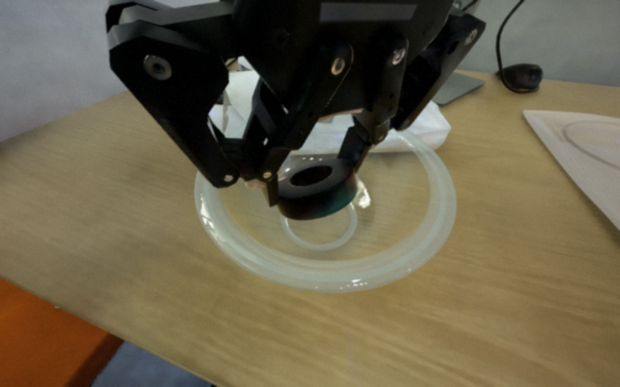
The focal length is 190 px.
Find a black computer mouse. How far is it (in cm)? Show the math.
Location: (530, 74)
Edge pixels: (523, 62), (523, 90)
Size in pixels = 90 - 62 = 28 px
True size ≈ 6.4 cm
Distance = focal length × true size / size in pixels = 190 × 6.4 / 28 = 43.4 cm
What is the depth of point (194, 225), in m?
0.187
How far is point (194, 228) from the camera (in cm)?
18.5
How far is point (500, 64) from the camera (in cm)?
38.0
